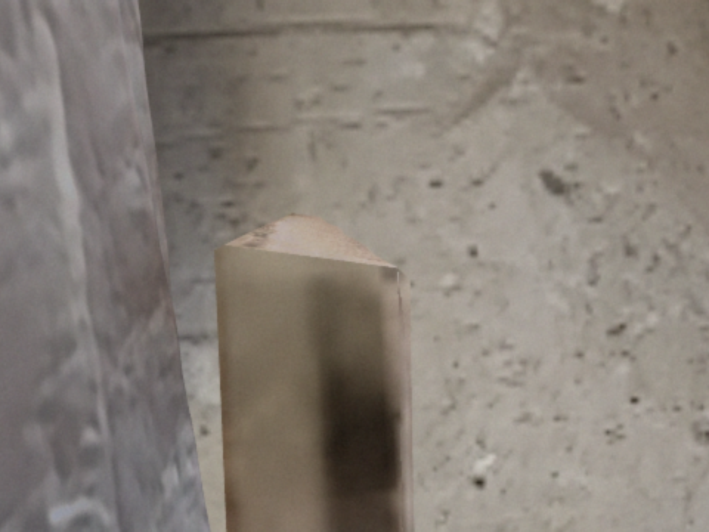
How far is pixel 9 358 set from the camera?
17.2cm

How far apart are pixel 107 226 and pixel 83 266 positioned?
0.01 metres

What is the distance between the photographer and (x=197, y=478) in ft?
0.89

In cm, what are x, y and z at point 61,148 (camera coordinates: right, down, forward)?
(-5.7, -2.3, 18.9)

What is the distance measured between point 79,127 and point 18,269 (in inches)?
1.42

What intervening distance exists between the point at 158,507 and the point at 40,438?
6.8 cm

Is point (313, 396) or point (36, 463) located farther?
point (36, 463)

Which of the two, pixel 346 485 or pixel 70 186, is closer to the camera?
pixel 346 485

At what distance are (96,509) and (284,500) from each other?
0.16 m

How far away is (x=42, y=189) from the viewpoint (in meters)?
0.18

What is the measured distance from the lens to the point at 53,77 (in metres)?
0.18

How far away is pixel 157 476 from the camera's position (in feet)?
0.80

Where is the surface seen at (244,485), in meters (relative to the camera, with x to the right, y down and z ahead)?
(-0.006, 0.013, 0.055)

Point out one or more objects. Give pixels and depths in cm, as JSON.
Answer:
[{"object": "long rectangular slab", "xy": [297, 452], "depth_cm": 5.6}]

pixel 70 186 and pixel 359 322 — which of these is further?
pixel 70 186

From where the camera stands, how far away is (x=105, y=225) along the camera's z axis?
0.21 metres

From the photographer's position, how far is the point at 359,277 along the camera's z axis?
5.6cm

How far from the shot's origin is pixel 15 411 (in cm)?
17.4
